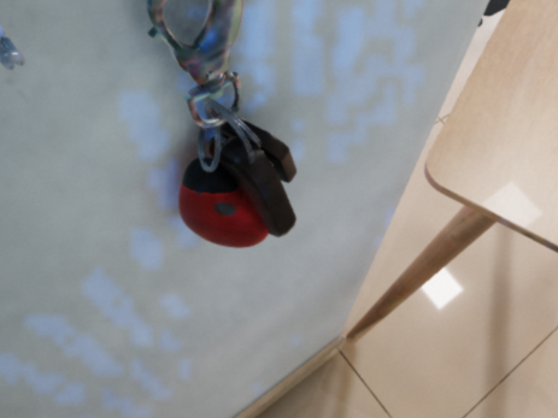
Prompt: Which is closer to the camera if you compare the surface at [489, 204] and the surface at [430, 398]?
Response: the surface at [489, 204]

Prompt: Would you say the surface at [30, 143] or the surface at [542, 296] is farther from the camera?
Response: the surface at [542, 296]

Prompt: What distance separates the surface at [41, 109] from the camera in cm?
Response: 16.2 cm

Prompt: Estimate how far from the lens the surface at [153, 289] is. Report lengths in cm.
Response: 30.3 cm

Prompt: What depth would a depth sensor at the camera report for the surface at [142, 180] in cm?
Response: 21.6 cm

Prompt: dist the surface at [142, 180] to the surface at [153, 289] in cm?
Response: 10.4 cm

